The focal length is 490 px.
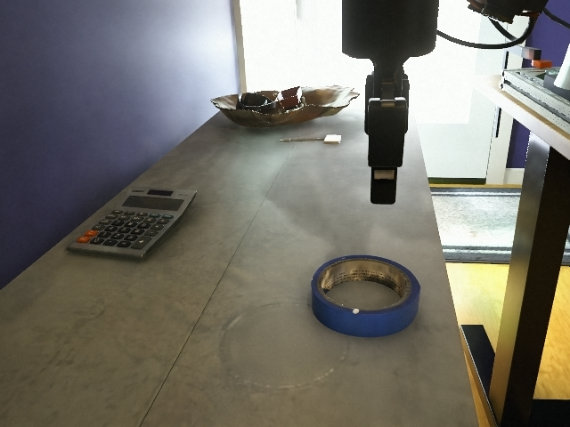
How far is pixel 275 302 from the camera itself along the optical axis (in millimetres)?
447

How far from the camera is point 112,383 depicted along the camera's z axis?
365mm

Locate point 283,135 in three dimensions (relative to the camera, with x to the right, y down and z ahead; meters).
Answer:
(-0.003, -0.149, 0.931)

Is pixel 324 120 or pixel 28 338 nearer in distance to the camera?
pixel 28 338

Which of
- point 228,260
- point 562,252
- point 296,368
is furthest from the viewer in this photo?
point 562,252

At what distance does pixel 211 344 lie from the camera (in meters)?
0.40

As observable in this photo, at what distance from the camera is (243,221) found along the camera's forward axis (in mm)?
602

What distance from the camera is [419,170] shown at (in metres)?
0.73

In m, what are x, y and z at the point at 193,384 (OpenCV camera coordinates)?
(-0.068, 0.127, 0.360)

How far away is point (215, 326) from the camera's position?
0.42m

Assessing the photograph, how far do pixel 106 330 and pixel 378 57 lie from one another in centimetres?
32.0

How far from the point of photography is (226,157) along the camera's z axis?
32.75 inches

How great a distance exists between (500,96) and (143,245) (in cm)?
78.5

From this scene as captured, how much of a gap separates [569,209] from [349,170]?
0.40m

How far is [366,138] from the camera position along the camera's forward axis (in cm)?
89.0

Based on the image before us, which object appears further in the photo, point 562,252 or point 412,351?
point 562,252

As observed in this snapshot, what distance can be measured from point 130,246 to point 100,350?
15.9 cm
